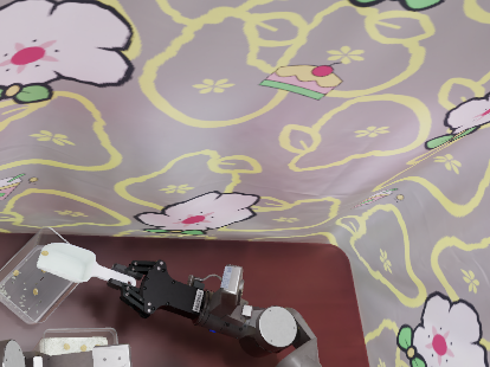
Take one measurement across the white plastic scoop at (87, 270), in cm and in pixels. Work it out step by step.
Real size: about 4.6 cm
Edge pixels: (83, 281), (94, 253)
Apparent size = sqrt((94 - 83)^2 + (281 - 253)^2) = 30 px
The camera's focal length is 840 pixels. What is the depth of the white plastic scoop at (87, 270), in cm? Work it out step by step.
Depth = focal length * real size / apparent size = 840 * 4.6 / 30 = 128.8 cm
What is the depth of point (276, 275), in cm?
154.7
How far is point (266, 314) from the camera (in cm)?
130.6
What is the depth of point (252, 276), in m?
1.527
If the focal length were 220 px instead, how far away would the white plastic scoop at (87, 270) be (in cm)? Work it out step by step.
Depth = focal length * real size / apparent size = 220 * 4.6 / 30 = 33.7 cm
